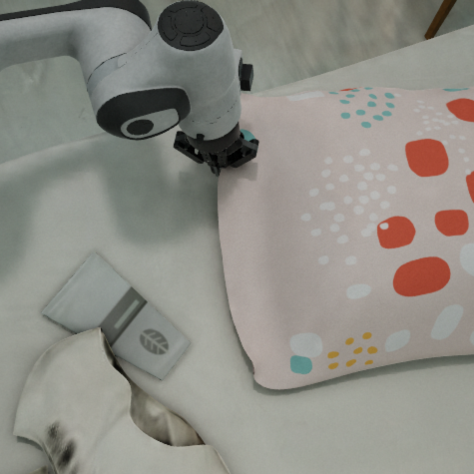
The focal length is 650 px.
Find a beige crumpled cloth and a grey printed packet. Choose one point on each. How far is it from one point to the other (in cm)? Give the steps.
Beige crumpled cloth: pixel (152, 456), depth ≈ 90.3 cm
Grey printed packet: pixel (87, 303), depth ≈ 98.8 cm
Offset across the image ≈ 23.1 cm
Depth offset = 98.8 - 90.3 = 8.5 cm
Total distance = sqrt(offset across the image^2 + depth offset^2) = sqrt(23.1^2 + 8.5^2) = 24.6 cm
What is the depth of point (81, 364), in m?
0.93
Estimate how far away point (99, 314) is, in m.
0.98
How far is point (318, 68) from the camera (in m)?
1.64
